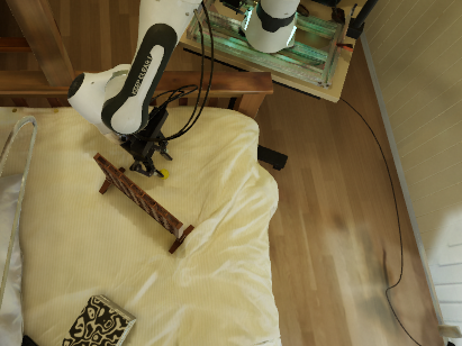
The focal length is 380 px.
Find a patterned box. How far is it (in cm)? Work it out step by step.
Location: (96, 335)
Endpoints: (76, 317), (120, 345)
Apparent size = sqrt((120 - 76)^2 + (345 - 317)^2) = 52 px
Real size ≈ 12.7 cm
Depth = focal length * real size / apparent size = 380 * 12.7 / 52 = 92.8 cm
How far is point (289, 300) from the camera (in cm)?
182.2
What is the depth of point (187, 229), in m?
1.076
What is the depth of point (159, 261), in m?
1.059
